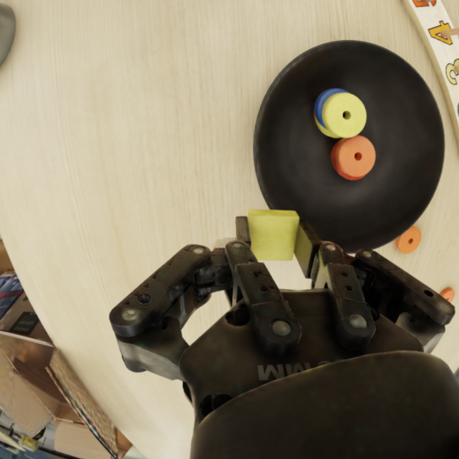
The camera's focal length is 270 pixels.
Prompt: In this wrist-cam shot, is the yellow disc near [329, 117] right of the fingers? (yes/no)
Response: yes

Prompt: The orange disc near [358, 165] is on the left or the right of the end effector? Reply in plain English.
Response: With respect to the fingers, the orange disc near [358, 165] is located on the right.

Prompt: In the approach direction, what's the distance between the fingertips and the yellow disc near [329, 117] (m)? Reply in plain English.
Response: The approach depth from the fingertips to the yellow disc near [329, 117] is about 0.047 metres.

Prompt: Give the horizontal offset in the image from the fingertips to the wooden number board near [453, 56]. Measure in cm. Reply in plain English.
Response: The left-right offset of the wooden number board near [453, 56] with respect to the end effector is 21.8 centimetres right.

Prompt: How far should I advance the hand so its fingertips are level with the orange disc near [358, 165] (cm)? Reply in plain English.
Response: The along-axis distance from the fingertips to the orange disc near [358, 165] works out to 5.8 centimetres.

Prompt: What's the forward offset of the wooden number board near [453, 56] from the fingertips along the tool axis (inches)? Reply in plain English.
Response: Measured along the approach axis, the fingertips are short of the wooden number board near [453, 56] by 3.2 inches.

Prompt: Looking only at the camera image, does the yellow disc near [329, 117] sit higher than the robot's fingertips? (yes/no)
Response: Yes.

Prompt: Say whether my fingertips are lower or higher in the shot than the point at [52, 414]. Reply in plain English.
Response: In the shot, the fingertips appear higher than the point at [52, 414].

